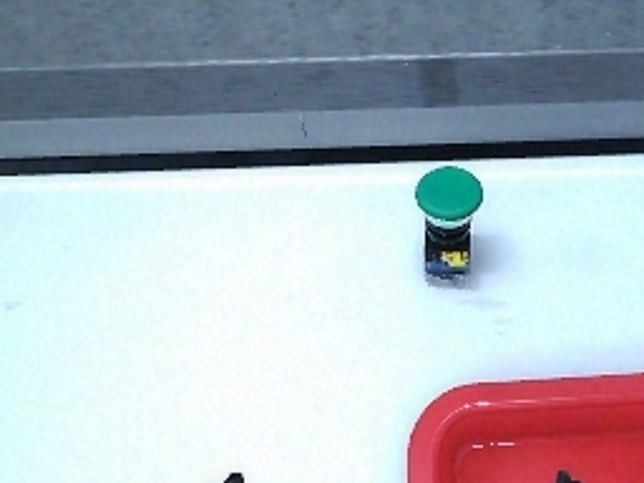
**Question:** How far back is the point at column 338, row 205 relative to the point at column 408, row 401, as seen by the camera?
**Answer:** 9.3 cm

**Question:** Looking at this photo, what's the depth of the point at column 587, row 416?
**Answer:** 24.7 cm

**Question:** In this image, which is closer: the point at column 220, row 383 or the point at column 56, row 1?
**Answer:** the point at column 220, row 383

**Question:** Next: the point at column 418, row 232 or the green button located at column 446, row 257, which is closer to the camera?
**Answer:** the green button located at column 446, row 257

